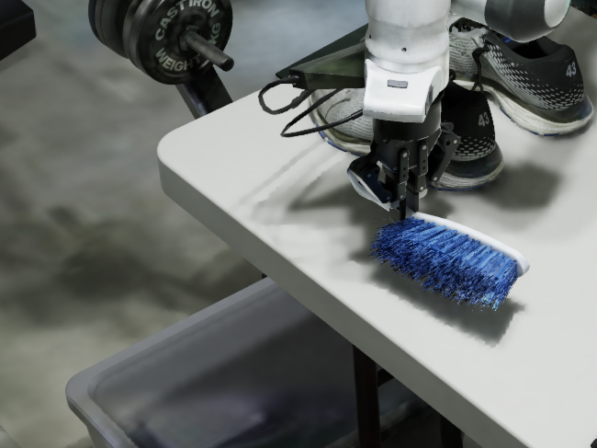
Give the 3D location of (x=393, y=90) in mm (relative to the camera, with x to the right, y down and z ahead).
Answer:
(97, -136, 1858)

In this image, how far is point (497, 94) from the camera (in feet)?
7.357

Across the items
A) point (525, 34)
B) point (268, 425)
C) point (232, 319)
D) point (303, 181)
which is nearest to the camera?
point (525, 34)

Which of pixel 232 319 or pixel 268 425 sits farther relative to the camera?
pixel 232 319

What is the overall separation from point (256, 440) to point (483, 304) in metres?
0.806

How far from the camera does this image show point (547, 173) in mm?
2140

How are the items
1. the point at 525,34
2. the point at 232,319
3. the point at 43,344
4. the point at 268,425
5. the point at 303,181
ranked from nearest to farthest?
1. the point at 525,34
2. the point at 303,181
3. the point at 268,425
4. the point at 232,319
5. the point at 43,344

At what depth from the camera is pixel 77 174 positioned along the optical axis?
12.139ft

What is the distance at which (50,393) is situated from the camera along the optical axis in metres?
3.184

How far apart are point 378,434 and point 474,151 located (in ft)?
2.066

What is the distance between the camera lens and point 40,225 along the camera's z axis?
357.0 centimetres

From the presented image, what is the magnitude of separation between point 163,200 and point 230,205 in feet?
4.902

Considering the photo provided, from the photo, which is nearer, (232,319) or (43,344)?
(232,319)

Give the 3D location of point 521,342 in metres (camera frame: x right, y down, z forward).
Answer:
(0.233, 0.124, 1.908)

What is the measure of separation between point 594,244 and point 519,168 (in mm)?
164

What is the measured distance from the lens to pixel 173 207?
3590 millimetres

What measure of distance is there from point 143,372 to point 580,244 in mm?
991

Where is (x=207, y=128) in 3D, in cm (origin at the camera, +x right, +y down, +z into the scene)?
(-11.3, -11.9, 225.9)

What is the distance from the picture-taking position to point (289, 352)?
283.7 centimetres

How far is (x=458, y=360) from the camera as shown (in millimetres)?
1893

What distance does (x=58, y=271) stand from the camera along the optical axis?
345.2 centimetres

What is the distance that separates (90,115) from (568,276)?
2.038 metres

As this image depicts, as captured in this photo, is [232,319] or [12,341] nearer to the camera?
[232,319]
